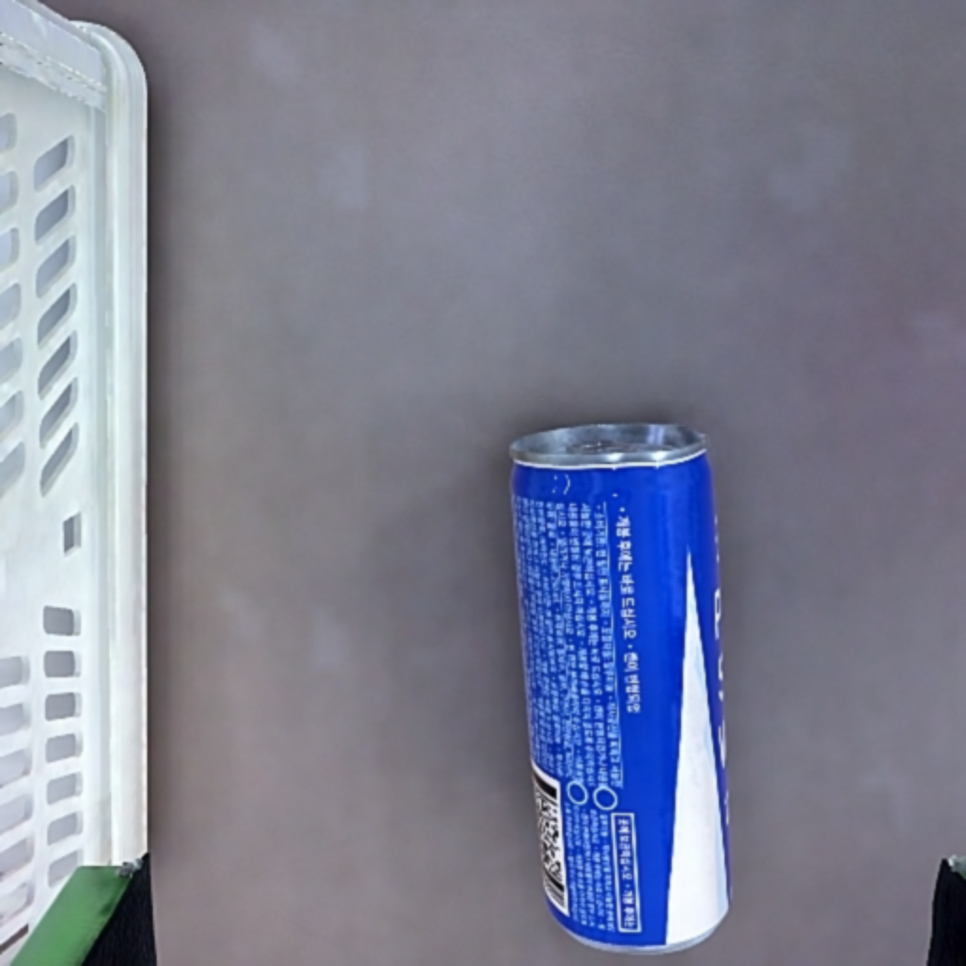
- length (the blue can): 0.138m.
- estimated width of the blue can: 0.050m.
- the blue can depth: 0.244m.
